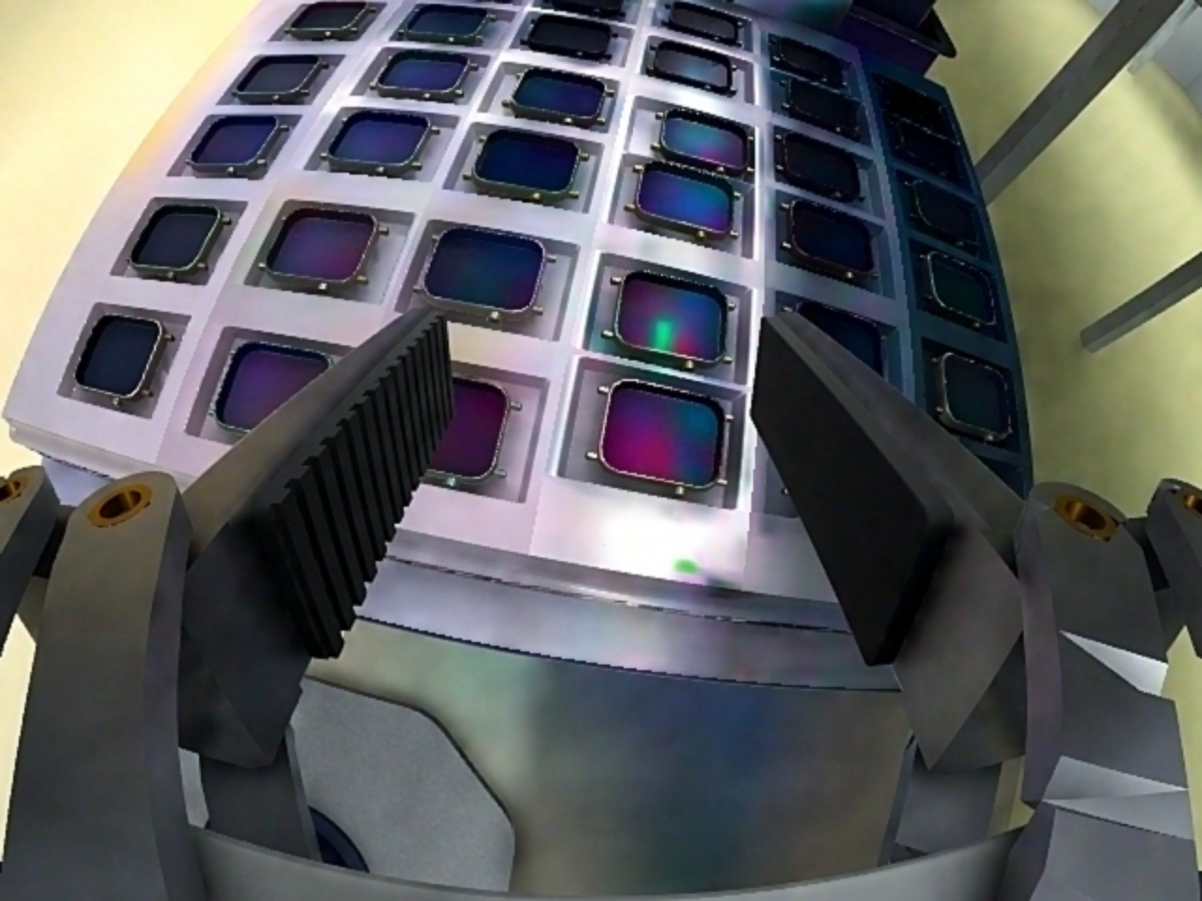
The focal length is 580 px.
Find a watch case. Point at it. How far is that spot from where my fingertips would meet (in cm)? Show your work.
Where the fingertips would meet: pixel (603, 354), depth: about 10.8 cm
Watch case: pixel (673, 430), depth: about 21.8 cm
Ahead = object depth - fingertip depth = 21.8 - 10.8 = 11.0 cm
Right of the fingertips: about 2.7 cm
Down from the fingertips: about 1.1 cm
Distance = sqrt(ahead^2 + right^2 + down^2) = sqrt(11.0^2 + 2.7^2 + 1.1^2) = 11.4 cm
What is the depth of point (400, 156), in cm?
23.9
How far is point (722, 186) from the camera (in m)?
0.257
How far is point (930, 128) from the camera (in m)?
0.310
